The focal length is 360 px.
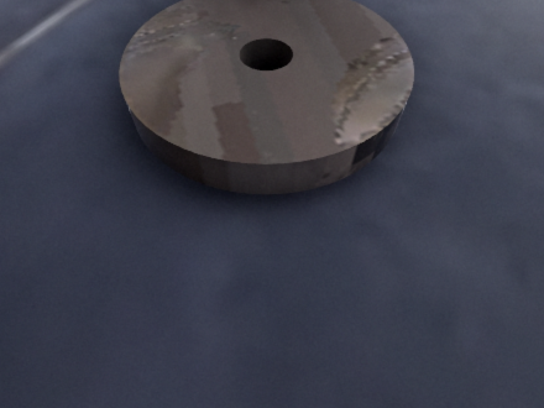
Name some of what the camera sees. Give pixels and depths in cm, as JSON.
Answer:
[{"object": "small brown metal disc", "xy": [314, 90], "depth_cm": 7.4}]

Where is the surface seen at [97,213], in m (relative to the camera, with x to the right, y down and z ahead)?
(-0.033, 0.002, 0.068)

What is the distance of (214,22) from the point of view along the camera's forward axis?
8.8cm

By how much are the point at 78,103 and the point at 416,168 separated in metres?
0.078

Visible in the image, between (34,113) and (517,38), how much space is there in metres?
0.127

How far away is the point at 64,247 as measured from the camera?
0.210 ft

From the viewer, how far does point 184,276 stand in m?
0.061

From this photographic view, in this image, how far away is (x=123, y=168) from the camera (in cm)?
7.4

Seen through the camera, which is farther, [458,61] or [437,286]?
[458,61]

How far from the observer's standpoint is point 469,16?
108mm

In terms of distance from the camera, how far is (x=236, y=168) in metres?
0.065

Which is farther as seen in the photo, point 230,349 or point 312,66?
point 312,66

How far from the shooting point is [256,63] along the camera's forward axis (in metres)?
0.089

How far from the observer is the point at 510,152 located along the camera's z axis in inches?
3.08

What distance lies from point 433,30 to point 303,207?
72 mm

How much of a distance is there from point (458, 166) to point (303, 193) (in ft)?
0.108

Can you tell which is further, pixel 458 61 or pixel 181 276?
pixel 458 61

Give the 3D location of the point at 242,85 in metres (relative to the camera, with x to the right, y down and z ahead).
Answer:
(-0.006, -0.024, 0.075)
